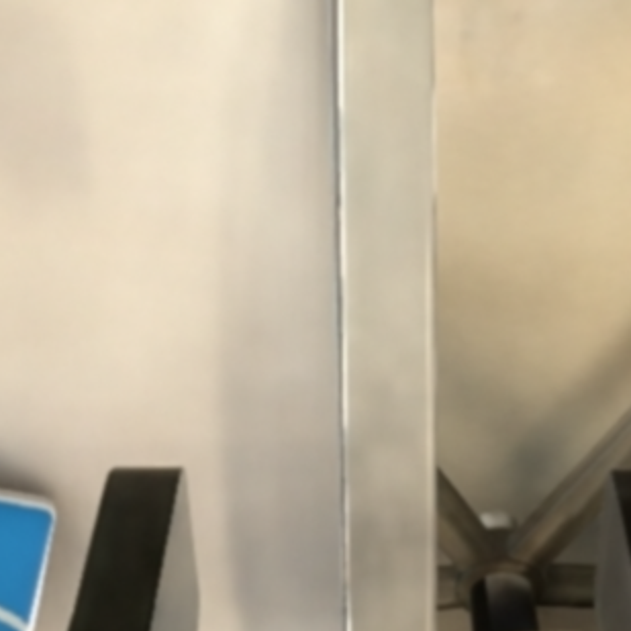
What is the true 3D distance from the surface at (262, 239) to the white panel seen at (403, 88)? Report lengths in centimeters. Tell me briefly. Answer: Estimated: 4 cm.
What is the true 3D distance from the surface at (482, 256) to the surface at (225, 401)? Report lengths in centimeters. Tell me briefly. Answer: Estimated: 104 cm.
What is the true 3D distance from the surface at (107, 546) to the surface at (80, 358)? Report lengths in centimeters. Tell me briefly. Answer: Estimated: 6 cm.
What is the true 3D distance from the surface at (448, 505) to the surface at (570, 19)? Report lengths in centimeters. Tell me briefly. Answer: Estimated: 47 cm.
